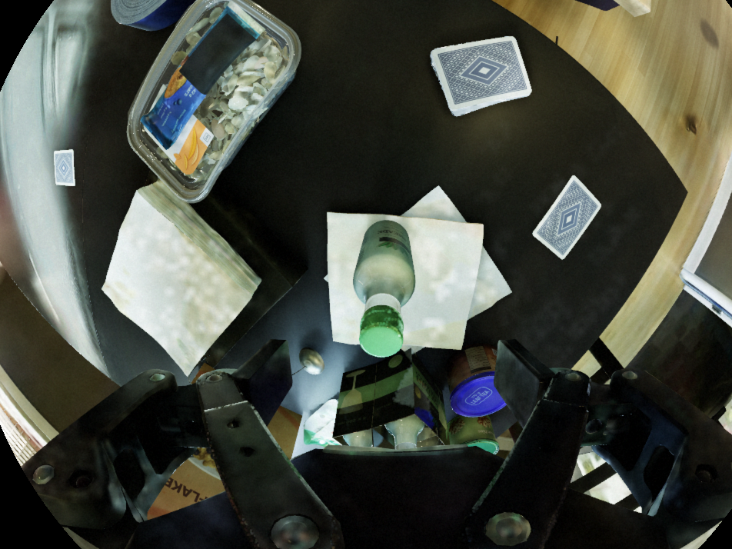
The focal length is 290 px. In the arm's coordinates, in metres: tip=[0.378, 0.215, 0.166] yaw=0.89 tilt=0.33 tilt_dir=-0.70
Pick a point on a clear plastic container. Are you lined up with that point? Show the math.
Clear plastic container: pixel (270, 94)
Going straight down, the gripper lands at: (393, 268)
Error right in the picture: about -0.097 m
Error up in the picture: about 0.129 m
Picture right, in the arm's axes = (cos(yaw), sin(yaw)) = (cos(0.89), sin(0.89)) = (0.629, 0.777)
Picture up, in the arm's axes = (-sin(yaw), cos(yaw)) = (-0.777, 0.629)
Move = error right * picture right + error up * picture up = -0.097 * (0.629, 0.777) + 0.129 * (-0.777, 0.629) = (-0.161, 0.006) m
Target = tip + move = (0.378, 0.215) + (-0.161, 0.006) = (0.217, 0.221) m
Length of the move = sqrt((-0.161)^2 + 0.006^2) = 0.161 m
Lined up (within 0.02 m)? 0.161 >= 0.02, so no
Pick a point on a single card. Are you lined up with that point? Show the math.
Single card: pixel (572, 212)
Going straight down, the gripper lands at: (393, 268)
Error right in the picture: about 0.214 m
Error up in the picture: about 0.018 m
Picture right, in the arm's axes = (cos(yaw), sin(yaw)) = (cos(0.89), sin(0.89)) = (0.629, 0.777)
Picture up, in the arm's axes = (-sin(yaw), cos(yaw)) = (-0.777, 0.629)
Move = error right * picture right + error up * picture up = 0.214 * (0.629, 0.777) + 0.018 * (-0.777, 0.629) = (0.121, 0.178) m
Target = tip + move = (0.378, 0.215) + (0.121, 0.178) = (0.499, 0.393) m
Length of the move = sqrt(0.121^2 + 0.178^2) = 0.215 m
Lined up (within 0.02 m)? 0.215 >= 0.02, so no
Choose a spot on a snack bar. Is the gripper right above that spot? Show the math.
Snack bar: pixel (201, 62)
Going straight down, the gripper lands at: (393, 268)
Error right in the picture: about -0.157 m
Error up in the picture: about 0.169 m
Picture right, in the arm's axes = (cos(yaw), sin(yaw)) = (cos(0.89), sin(0.89)) = (0.629, 0.777)
Picture up, in the arm's axes = (-sin(yaw), cos(yaw)) = (-0.777, 0.629)
Move = error right * picture right + error up * picture up = -0.157 * (0.629, 0.777) + 0.169 * (-0.777, 0.629) = (-0.230, -0.016) m
Target = tip + move = (0.378, 0.215) + (-0.230, -0.016) = (0.148, 0.199) m
Length of the move = sqrt((-0.230)^2 + (-0.016)^2) = 0.231 m
Lined up (within 0.02 m)? 0.231 >= 0.02, so no
